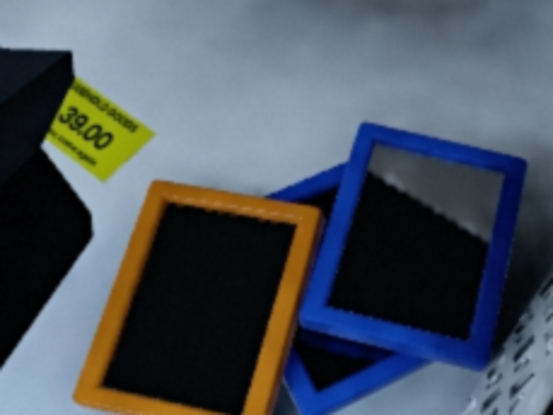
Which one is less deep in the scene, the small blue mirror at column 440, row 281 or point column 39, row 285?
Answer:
point column 39, row 285
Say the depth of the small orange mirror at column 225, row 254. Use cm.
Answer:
20.1 centimetres
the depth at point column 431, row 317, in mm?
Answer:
190 millimetres
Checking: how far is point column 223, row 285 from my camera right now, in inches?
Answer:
7.8 inches
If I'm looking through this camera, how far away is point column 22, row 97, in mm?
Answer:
83 millimetres
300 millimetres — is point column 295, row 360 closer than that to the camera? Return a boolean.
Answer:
true
